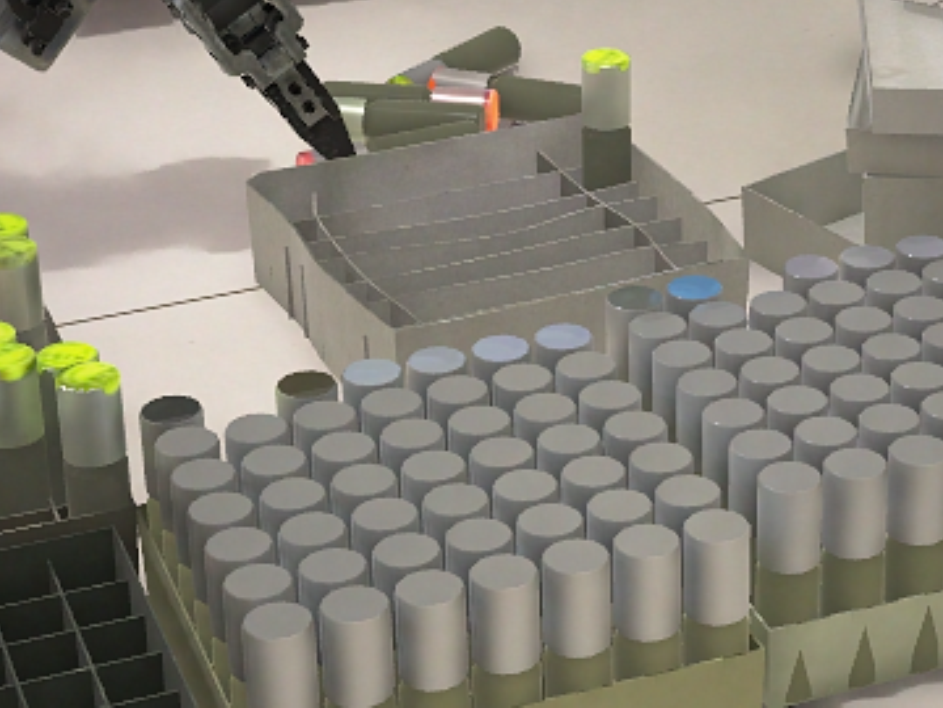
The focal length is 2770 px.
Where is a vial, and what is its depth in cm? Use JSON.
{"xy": [11, 413], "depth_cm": 85.0}
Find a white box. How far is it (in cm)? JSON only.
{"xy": [923, 153], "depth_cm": 101.1}
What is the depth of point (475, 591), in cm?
75.1
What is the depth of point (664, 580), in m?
0.77
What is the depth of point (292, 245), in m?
1.03
